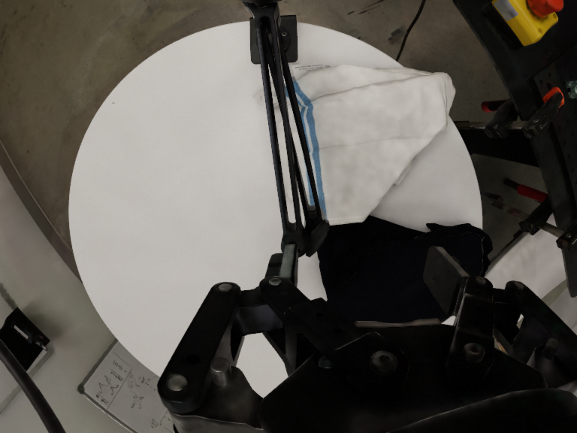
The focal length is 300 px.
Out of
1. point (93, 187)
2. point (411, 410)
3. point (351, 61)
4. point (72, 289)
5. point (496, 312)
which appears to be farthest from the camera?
point (72, 289)

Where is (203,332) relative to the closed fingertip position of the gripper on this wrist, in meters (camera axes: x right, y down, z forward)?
(-0.067, 0.013, -0.081)

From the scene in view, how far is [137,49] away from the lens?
106.6 centimetres

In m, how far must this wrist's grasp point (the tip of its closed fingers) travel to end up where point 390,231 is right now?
0.37

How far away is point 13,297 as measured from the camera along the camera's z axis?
36.22 inches

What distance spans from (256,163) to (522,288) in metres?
0.44

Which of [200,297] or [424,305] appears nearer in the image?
[424,305]

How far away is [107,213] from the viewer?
538 mm

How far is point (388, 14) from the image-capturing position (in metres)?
0.98

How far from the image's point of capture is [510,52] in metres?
0.30

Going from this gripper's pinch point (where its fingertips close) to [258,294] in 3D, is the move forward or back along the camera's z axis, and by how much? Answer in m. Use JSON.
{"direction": "back", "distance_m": 0.051}

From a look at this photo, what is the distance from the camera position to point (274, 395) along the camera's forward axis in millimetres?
64

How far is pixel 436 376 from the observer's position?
0.07 meters

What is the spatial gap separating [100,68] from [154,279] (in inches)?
44.88

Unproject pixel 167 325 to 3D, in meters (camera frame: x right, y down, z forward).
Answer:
(-0.274, 0.245, 0.610)

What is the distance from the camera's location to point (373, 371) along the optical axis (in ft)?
0.20

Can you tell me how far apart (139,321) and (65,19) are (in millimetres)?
1541

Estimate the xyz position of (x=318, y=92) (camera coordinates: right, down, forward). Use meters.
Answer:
(0.044, -0.181, 0.411)

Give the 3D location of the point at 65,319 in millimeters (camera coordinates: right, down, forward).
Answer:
(-1083, 499, 1121)

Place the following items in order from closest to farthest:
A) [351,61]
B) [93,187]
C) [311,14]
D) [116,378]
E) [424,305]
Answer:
[351,61] → [424,305] → [93,187] → [311,14] → [116,378]

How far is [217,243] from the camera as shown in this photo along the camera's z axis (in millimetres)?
544

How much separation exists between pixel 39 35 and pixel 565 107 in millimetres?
2091

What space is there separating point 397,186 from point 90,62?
144.3cm

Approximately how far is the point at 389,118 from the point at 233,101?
252 millimetres

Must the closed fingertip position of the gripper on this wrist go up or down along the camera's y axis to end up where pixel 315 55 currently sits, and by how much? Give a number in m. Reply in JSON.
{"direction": "up", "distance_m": 0.284}

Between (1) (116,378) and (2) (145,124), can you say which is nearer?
(2) (145,124)

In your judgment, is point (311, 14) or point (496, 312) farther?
point (311, 14)
